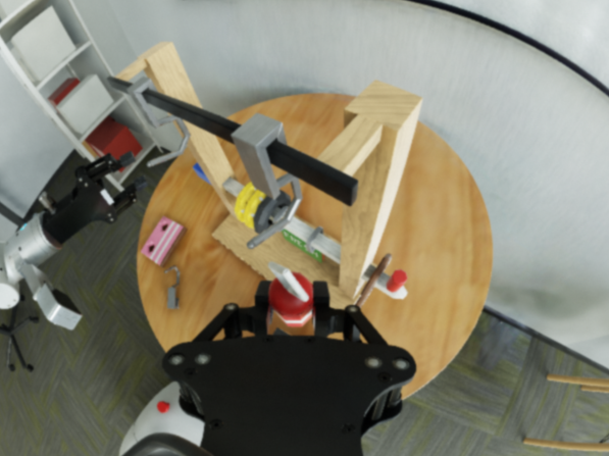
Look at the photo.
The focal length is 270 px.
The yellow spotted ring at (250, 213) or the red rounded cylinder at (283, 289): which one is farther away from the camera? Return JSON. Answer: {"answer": "yellow spotted ring"}
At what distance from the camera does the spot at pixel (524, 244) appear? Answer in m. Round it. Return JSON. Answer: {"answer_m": 0.55}
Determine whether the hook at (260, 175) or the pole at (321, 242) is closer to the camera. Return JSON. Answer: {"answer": "hook"}
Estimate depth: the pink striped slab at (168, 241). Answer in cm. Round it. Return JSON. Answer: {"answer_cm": 39}
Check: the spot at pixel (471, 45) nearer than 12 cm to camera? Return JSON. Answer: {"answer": false}
